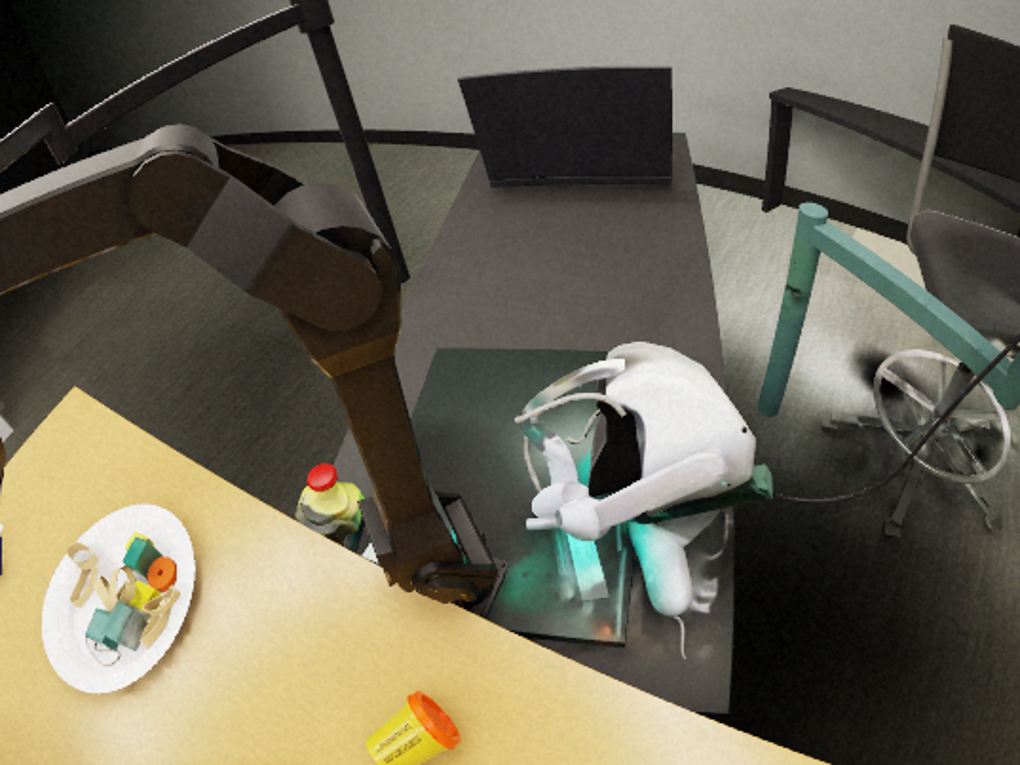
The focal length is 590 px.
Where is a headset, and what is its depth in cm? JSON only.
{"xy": [684, 420], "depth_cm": 42.9}
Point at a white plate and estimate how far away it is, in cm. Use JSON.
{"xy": [171, 540], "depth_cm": 57.3}
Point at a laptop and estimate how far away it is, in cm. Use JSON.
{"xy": [553, 135], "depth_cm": 94.2}
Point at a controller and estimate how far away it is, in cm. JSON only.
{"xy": [663, 595], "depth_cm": 50.4}
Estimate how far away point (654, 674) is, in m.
0.495
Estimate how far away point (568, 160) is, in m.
0.992
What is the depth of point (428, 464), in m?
0.674
